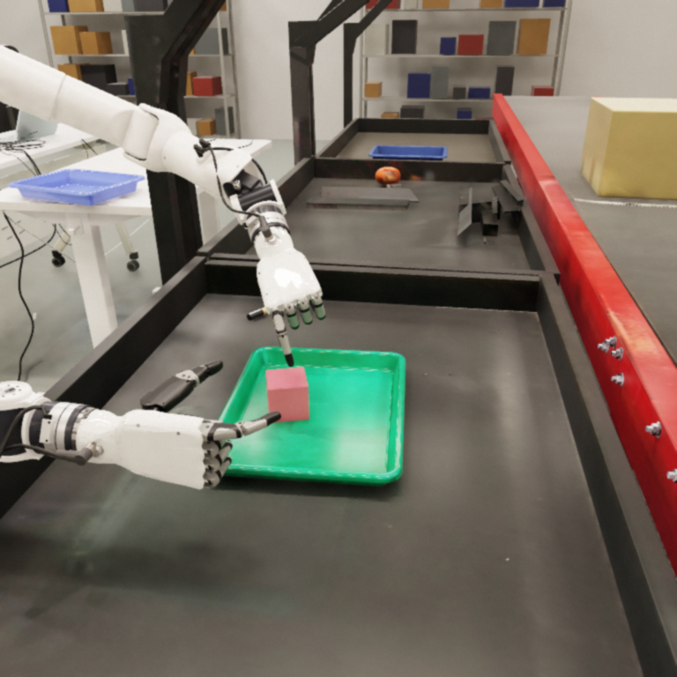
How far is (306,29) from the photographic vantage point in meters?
2.17

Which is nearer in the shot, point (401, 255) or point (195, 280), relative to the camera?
point (195, 280)

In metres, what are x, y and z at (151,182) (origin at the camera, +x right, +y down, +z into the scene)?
(-0.364, -0.303, 1.226)

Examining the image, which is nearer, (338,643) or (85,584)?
(338,643)

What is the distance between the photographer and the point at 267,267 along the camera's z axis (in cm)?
88.7

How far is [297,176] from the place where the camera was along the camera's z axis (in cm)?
218.2

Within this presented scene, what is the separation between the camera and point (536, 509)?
0.77 metres

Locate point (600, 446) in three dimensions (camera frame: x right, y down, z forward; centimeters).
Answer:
(31.2, 12.8, 74.9)

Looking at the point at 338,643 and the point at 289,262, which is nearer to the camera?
the point at 338,643

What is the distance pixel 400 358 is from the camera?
105.3 cm

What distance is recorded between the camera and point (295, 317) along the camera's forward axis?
0.86 metres

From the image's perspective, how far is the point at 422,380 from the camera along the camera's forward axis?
1.05 metres

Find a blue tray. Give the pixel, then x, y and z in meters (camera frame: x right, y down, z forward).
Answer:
[54, 182], at (-0.888, -0.486, 1.969)

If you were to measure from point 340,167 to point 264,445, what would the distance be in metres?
1.76

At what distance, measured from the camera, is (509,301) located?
129.3 centimetres

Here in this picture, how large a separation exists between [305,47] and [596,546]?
1.99 metres

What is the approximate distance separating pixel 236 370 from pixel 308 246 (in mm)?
691

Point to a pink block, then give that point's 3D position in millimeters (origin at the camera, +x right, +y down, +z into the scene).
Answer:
(280, 399), at (-84, 89, 915)

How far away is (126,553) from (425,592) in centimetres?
33.2
